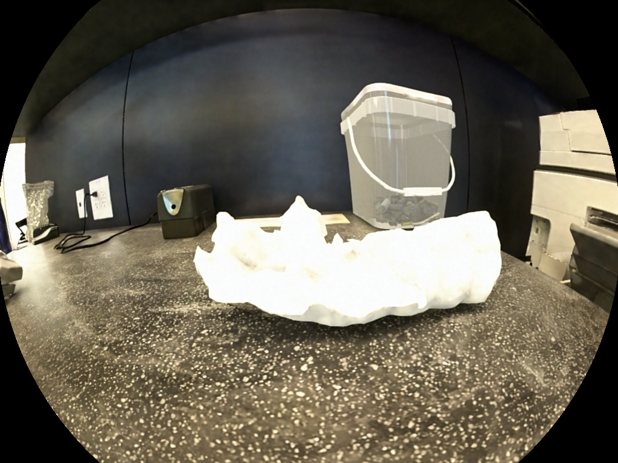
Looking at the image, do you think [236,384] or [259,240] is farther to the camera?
[259,240]

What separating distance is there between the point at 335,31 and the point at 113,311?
773 mm

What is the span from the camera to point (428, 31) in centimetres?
42.1

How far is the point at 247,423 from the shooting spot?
0.068 m

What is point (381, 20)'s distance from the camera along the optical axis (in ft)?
1.367

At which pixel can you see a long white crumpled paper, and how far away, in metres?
(234,266), 0.124 metres

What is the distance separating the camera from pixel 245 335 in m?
0.132

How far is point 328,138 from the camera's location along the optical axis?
524mm

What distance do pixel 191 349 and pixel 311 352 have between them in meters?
0.080

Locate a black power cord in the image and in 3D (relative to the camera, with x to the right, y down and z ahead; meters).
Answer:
(96,244), at (-0.516, 0.032, 0.341)

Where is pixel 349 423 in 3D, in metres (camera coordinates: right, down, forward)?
(0.018, 0.087, 0.068)

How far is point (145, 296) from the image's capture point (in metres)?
0.169

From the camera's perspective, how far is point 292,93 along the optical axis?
0.487m

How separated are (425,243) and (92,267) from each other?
45.1 centimetres

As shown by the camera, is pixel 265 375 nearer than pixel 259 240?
Yes

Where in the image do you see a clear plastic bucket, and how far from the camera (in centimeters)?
(398, 129), 29.6 centimeters

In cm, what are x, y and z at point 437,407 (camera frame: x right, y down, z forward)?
(6.2, 8.5, 6.6)

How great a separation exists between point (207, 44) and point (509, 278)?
2.791 feet

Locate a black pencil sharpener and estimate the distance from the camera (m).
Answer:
(175, 214), 0.361 m

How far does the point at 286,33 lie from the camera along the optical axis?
431 millimetres

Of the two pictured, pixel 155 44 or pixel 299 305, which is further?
pixel 155 44
